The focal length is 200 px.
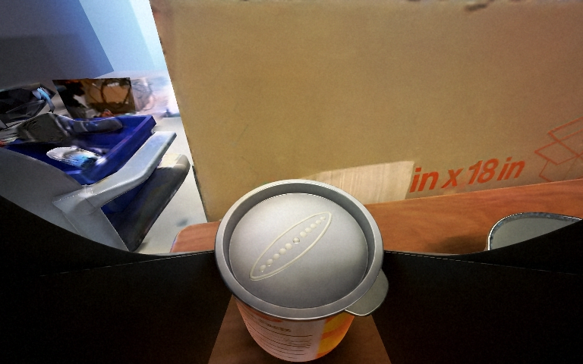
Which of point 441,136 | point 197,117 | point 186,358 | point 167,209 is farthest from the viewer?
point 167,209

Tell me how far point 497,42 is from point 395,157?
0.415 feet

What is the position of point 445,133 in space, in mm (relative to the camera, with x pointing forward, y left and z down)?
(209, -163, -52)

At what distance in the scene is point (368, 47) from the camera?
160mm

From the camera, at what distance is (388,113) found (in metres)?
0.189

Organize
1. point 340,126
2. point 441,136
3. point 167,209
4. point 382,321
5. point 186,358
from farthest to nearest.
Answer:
point 167,209
point 441,136
point 340,126
point 382,321
point 186,358

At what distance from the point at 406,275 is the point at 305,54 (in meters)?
0.160

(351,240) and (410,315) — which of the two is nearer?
(410,315)

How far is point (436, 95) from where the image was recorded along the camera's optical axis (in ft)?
0.621

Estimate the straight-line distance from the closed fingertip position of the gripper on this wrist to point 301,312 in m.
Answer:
0.055

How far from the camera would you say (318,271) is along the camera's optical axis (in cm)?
7.4

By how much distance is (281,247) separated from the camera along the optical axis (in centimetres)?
8.2

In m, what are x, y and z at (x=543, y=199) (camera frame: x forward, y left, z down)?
(0.206, -0.261, 0.018)

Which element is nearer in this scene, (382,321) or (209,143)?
(382,321)

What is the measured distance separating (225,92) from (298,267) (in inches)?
5.57

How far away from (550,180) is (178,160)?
3.096ft

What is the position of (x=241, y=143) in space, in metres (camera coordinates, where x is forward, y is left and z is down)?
(0.175, 0.044, -0.034)

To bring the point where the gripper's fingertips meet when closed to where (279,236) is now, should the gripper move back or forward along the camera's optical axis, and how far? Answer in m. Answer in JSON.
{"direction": "back", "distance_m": 0.025}

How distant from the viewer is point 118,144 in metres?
0.525

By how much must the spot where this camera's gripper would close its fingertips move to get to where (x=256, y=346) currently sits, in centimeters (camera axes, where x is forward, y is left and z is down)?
(0.1, 2.2, 5.3)

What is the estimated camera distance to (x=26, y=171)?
0.307 metres

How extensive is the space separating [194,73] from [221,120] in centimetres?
3.6

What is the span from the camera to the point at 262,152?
0.595 feet

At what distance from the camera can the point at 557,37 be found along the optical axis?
18.2cm

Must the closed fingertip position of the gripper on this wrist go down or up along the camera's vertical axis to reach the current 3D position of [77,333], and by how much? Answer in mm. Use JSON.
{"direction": "up", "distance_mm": 18}

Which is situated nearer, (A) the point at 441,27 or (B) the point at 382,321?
(B) the point at 382,321

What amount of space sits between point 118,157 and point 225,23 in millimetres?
542
